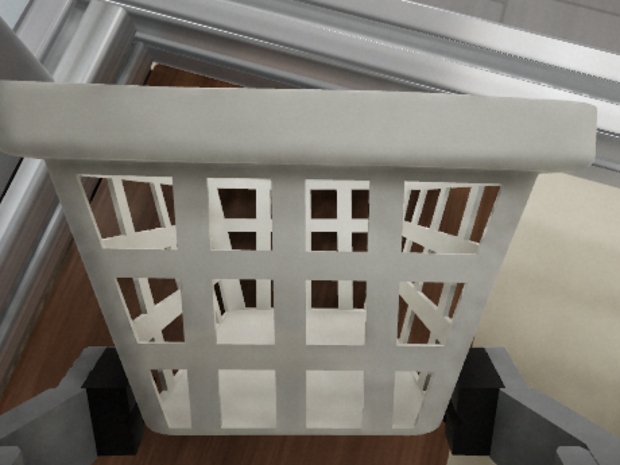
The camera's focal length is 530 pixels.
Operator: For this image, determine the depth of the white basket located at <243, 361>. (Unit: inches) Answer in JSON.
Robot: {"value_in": 4.0}
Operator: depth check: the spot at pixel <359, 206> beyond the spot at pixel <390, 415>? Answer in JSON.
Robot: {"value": true}
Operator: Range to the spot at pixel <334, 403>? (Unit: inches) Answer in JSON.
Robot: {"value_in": 4.7}
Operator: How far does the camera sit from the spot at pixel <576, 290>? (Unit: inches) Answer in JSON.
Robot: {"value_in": 13.8}
